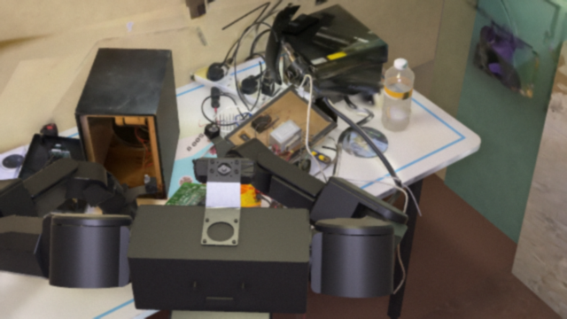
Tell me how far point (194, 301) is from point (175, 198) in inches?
30.61

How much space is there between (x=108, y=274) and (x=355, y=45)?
1.21 m

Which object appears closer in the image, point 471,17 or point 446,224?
point 471,17

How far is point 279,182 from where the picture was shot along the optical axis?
1675 millimetres

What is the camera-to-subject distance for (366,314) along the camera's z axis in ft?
9.16

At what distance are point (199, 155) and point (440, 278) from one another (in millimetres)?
1137

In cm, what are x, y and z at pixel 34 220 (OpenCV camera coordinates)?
(-40.6, 9.9, 138.7)

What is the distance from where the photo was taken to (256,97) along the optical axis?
2313mm

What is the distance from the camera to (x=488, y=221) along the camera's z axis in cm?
312.2

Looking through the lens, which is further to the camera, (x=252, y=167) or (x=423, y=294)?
(x=423, y=294)

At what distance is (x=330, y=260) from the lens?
48.90 inches

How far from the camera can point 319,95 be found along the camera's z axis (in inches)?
89.71

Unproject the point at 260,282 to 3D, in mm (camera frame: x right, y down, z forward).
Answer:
(-34, 178, 1234)

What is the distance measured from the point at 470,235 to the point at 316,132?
1.12 m

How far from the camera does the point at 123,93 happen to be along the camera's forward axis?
75.93 inches

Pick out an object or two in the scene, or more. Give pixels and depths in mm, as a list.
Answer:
- clear plastic water bottle [397, 81]: 2141 mm
- black box [337, 43]: 2269 mm

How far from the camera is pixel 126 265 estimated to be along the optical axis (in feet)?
4.12

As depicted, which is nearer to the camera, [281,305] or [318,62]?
[281,305]
